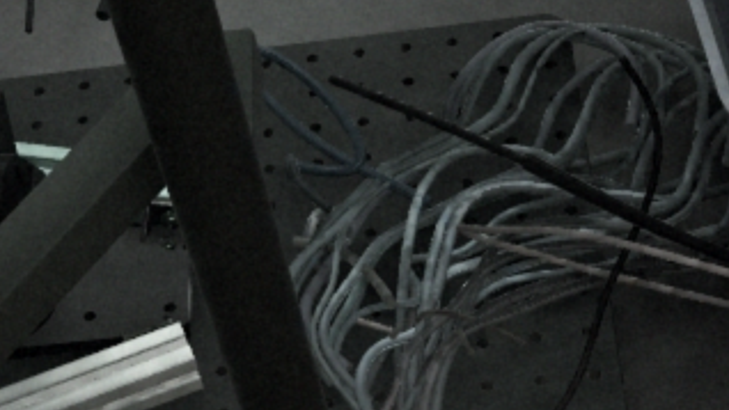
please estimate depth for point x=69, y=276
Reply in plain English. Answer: Point x=69, y=276 is at a depth of 61.3 cm.
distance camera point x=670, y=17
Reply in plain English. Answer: The camera sees point x=670, y=17 at a depth of 119.2 cm.
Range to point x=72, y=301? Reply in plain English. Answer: From the lens, point x=72, y=301 is about 107.7 cm away.
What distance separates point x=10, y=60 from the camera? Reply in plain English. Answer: Point x=10, y=60 sits 123.2 cm from the camera.
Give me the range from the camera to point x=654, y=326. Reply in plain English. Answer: The distance between the camera and point x=654, y=326 comes out to 105.8 cm.
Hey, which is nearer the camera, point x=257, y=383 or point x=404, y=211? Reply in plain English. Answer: Of point x=404, y=211 and point x=257, y=383, the one nearer the lens is point x=257, y=383.
